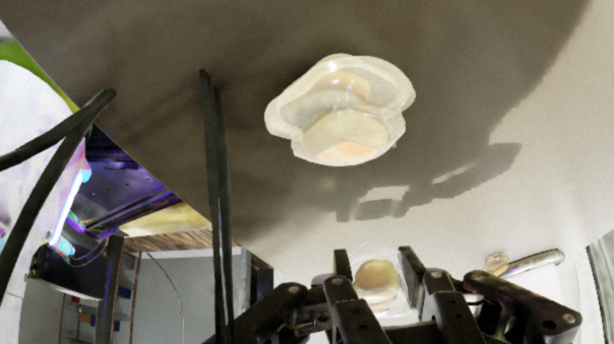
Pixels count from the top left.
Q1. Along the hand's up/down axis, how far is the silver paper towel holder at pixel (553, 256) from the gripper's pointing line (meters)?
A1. Down 0.107 meters

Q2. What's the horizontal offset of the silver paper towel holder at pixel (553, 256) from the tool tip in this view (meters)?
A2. Right 0.374 meters

